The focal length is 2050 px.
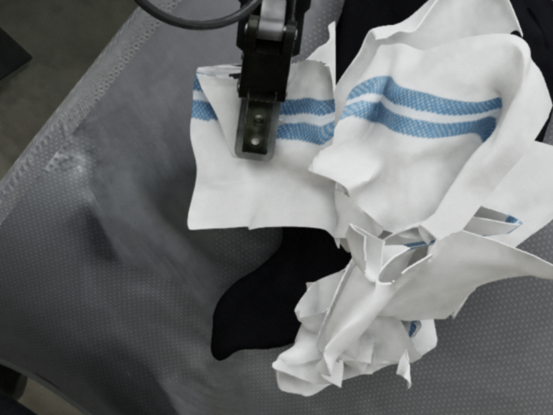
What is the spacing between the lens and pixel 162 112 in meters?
1.48

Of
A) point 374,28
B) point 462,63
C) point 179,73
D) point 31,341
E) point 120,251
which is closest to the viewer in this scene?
point 462,63

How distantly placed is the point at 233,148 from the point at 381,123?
0.09m

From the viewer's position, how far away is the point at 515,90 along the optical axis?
104.2 centimetres

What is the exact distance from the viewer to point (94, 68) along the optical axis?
4.815 feet

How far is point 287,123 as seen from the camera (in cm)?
111.1

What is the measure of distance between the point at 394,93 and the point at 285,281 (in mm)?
439

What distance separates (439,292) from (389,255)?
0.198 feet

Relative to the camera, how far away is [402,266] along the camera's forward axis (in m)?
1.16

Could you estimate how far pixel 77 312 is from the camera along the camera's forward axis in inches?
63.69

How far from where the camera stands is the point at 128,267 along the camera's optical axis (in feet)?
5.14

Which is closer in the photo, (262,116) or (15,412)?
(262,116)

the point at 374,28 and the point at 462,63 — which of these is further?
the point at 374,28

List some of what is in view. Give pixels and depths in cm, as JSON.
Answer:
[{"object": "white cloth", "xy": [433, 216], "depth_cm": 107.6}]

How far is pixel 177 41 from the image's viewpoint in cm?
144.4

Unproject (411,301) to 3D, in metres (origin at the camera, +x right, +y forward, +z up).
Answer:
(0.075, 1.135, -0.052)

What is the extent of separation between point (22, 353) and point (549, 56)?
56.0 centimetres

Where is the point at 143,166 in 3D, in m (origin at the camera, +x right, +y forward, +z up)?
(-0.098, 1.508, 0.030)
